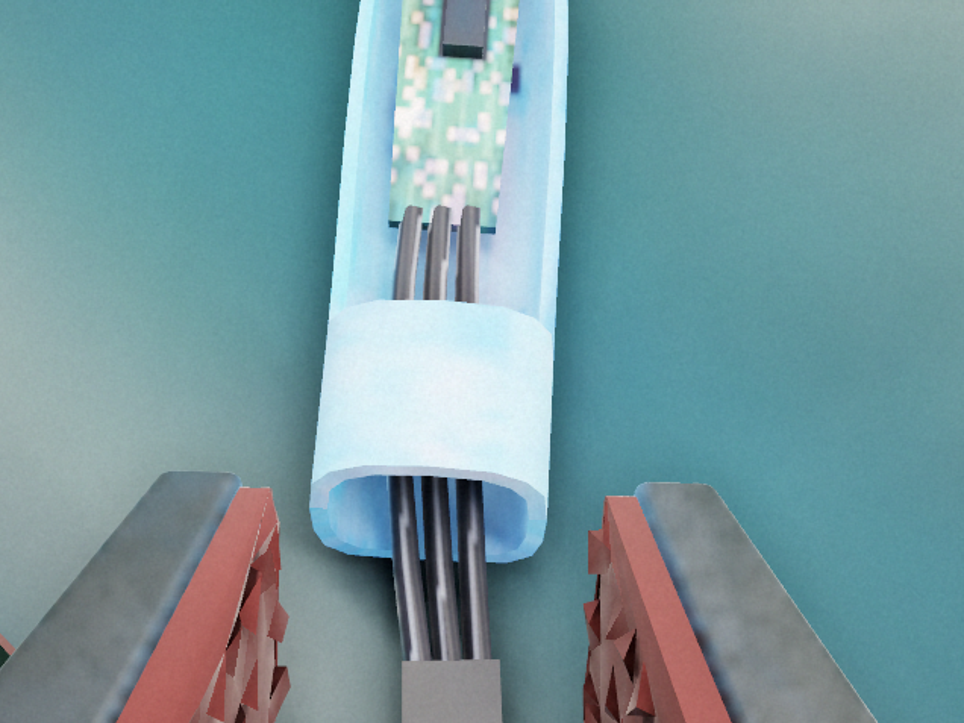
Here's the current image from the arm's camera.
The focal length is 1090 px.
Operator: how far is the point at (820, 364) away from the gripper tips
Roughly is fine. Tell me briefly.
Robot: From the end effector fingertips to the point at (820, 364) it is 6 cm.
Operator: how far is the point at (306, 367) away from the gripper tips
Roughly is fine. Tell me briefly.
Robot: From the end effector fingertips to the point at (306, 367) it is 4 cm.
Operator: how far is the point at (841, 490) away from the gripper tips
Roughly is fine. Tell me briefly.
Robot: From the end effector fingertips to the point at (841, 490) it is 5 cm.
